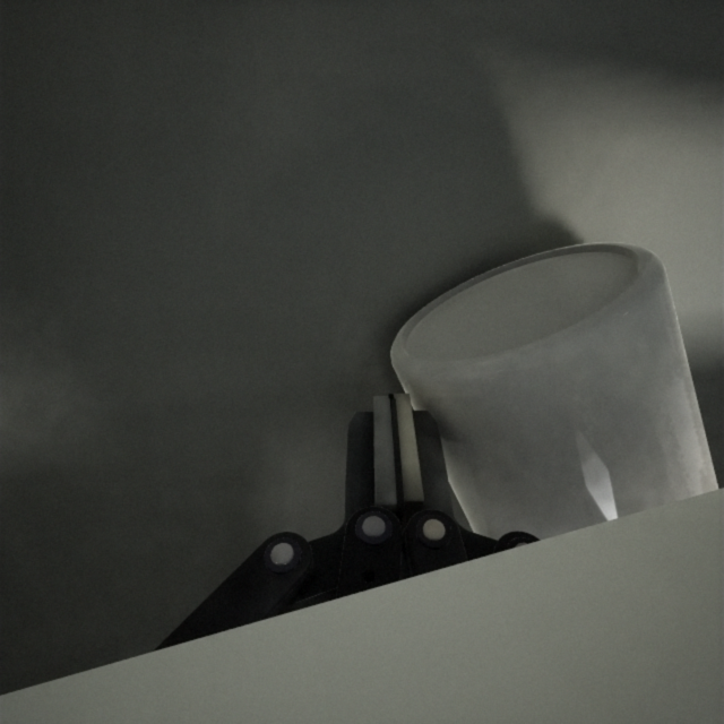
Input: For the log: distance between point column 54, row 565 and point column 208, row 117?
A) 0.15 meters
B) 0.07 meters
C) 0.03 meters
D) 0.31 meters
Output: A
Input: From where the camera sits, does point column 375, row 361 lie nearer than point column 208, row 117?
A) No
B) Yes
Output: A
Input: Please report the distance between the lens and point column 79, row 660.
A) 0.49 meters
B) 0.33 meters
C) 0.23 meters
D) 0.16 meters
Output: D
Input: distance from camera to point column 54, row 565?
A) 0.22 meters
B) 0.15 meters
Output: B
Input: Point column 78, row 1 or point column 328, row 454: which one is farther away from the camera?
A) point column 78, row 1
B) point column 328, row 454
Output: B
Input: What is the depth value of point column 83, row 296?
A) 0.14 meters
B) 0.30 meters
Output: A
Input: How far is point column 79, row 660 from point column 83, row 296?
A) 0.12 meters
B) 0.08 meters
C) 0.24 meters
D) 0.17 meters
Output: A
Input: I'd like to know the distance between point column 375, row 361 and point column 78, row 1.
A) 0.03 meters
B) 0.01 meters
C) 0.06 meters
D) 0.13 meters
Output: D
